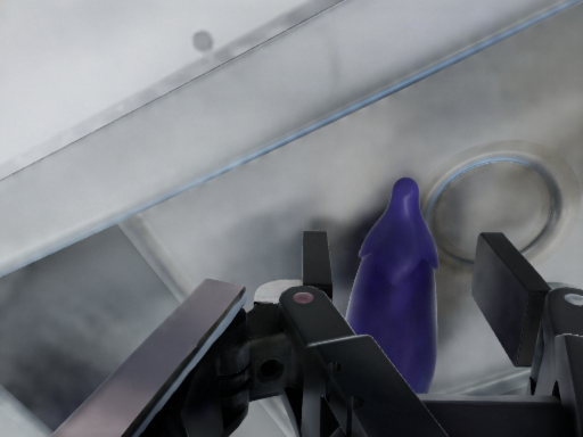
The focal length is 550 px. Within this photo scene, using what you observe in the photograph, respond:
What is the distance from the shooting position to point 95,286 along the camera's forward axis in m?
0.153

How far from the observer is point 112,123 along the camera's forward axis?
8.6 centimetres

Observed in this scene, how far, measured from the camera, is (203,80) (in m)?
0.082

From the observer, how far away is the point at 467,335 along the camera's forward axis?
0.200 m

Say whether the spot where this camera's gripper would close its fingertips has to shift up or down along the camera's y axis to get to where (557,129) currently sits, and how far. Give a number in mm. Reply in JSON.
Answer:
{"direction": "up", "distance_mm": 36}

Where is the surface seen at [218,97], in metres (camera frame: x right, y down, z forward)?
(-0.011, -0.018, 0.083)

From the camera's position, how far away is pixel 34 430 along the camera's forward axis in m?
0.122

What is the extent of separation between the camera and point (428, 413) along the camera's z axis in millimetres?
81

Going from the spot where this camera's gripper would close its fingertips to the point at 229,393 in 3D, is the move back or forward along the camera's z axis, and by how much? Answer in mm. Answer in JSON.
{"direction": "back", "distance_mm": 50}

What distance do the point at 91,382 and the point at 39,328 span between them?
2.0 centimetres

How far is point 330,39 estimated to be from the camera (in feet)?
0.257

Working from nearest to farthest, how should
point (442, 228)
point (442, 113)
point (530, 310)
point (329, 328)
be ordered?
point (329, 328) → point (530, 310) → point (442, 113) → point (442, 228)

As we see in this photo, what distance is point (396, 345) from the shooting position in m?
0.164

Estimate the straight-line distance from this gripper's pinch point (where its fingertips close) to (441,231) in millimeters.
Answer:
20

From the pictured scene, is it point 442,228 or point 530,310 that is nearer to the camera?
point 530,310

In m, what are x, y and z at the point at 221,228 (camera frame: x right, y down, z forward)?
(-0.023, 0.003, 0.177)

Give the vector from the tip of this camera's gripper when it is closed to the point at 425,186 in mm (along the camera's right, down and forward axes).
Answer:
(8, -20, 0)

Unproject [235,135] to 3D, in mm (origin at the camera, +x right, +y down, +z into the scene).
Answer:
(-9, -13, 85)

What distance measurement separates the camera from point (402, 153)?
163 millimetres

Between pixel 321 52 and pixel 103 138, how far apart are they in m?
0.037

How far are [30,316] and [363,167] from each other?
99 millimetres

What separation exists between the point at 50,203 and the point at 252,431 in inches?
5.39

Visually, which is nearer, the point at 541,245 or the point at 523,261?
the point at 523,261

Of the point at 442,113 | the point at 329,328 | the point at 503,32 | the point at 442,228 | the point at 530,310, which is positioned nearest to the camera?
the point at 503,32

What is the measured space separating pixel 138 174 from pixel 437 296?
131 mm

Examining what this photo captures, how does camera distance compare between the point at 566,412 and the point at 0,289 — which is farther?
the point at 0,289

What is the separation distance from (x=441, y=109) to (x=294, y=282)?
0.065m
